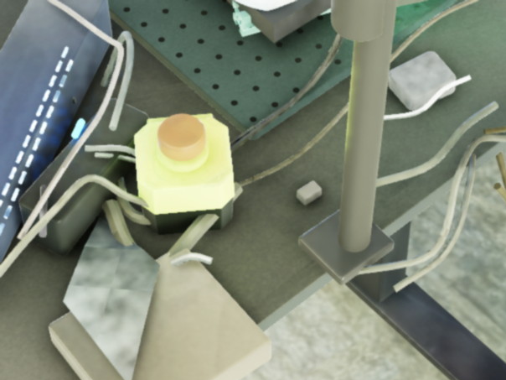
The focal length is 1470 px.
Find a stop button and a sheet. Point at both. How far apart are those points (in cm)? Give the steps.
Stop button: at (182, 188), depth ≈ 118.5 cm
Sheet: at (116, 303), depth ≈ 116.5 cm
Gap across the image ≈ 10.4 cm
Depth gap = 118.5 - 116.5 = 2.0 cm
Distance = √(gap across the image² + depth gap²) = √(10.4² + 2.0²) = 10.6 cm
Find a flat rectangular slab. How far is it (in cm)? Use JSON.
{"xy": [219, 340], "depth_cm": 114.7}
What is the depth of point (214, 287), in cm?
117.9
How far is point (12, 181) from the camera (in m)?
1.196
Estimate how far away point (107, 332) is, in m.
1.147
